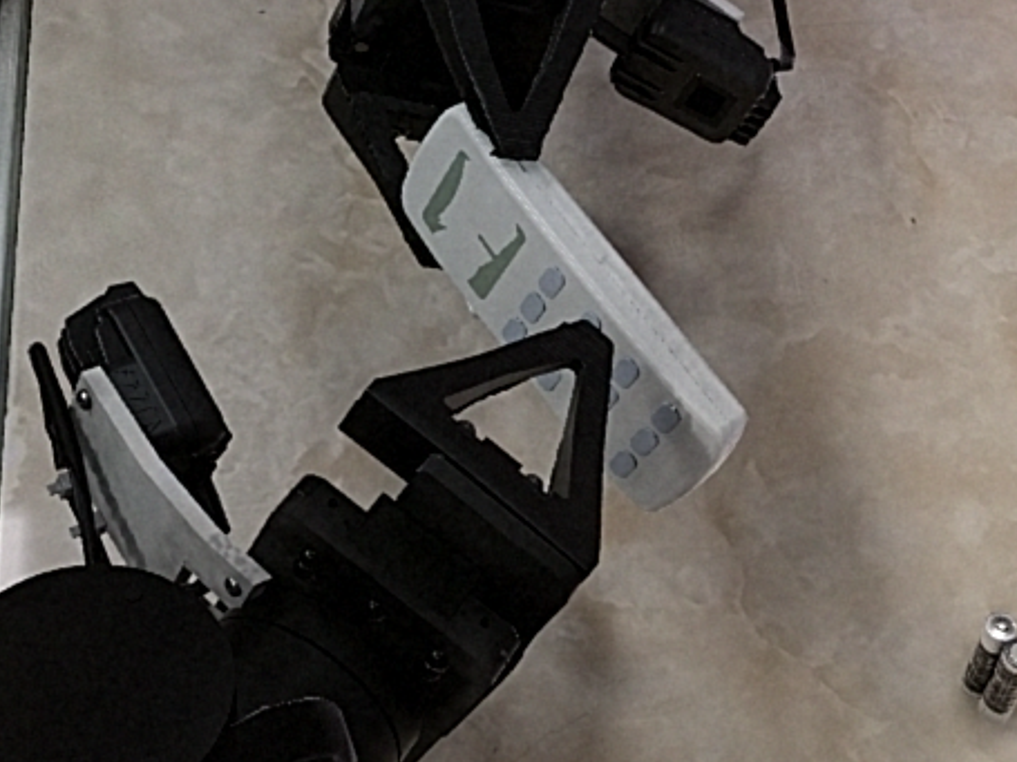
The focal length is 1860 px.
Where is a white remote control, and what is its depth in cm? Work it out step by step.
Location: (530, 217)
Opposite edges: (427, 135), (706, 479)
Span in pixels = √((706 − 427)² + (479 − 135)²) = 443 px
Real span ≈ 13.2 cm
Distance from the camera = focal length × real span ÷ span in pixels = 1860 × 13.2 ÷ 443 = 55.4 cm
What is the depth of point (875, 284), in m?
0.704
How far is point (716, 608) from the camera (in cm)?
62.3
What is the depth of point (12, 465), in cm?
65.6
